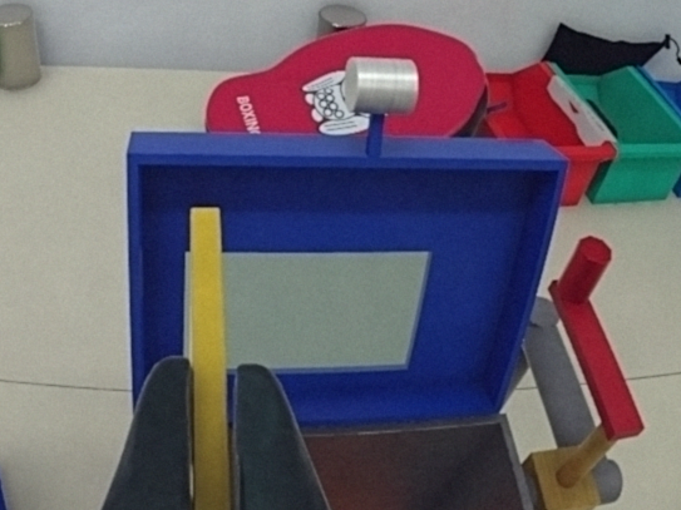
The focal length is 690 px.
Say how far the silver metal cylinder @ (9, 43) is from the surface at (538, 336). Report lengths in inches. about 21.8 in
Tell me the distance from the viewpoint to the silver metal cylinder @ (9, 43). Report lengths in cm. about 59.5 cm
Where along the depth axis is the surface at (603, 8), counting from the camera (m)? about 0.725 m
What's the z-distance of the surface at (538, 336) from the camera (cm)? about 32.7 cm
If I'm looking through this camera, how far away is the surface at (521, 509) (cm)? about 24.6 cm
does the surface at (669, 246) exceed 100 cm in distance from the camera nope
